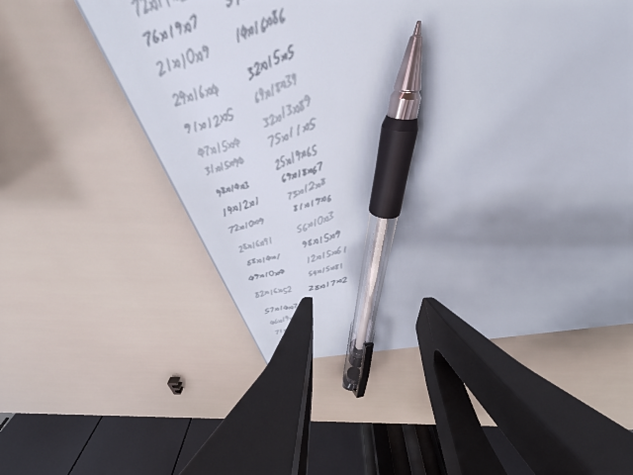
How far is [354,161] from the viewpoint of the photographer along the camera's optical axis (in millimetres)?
98

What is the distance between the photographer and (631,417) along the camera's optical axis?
0.191 metres

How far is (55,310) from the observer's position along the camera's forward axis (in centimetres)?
14.5

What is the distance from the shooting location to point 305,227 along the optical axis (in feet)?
0.369

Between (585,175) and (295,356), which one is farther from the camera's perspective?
(585,175)

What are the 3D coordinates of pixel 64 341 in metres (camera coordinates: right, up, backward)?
(-0.133, -0.055, -0.158)

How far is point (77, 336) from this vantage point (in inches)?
6.13

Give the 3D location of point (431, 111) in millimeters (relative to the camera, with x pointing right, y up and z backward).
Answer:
(34, 37, -89)

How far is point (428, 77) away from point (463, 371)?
0.077m

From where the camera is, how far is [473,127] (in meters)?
0.091

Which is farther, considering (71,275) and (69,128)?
(71,275)

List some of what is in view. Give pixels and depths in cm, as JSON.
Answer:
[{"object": "pen", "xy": [392, 161], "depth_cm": 8.8}]

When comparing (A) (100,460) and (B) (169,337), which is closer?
(B) (169,337)

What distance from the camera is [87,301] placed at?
141mm

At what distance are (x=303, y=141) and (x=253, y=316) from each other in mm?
82

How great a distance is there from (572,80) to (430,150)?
1.59 inches

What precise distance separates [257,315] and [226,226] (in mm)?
48

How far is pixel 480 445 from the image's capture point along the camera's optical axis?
0.072 meters
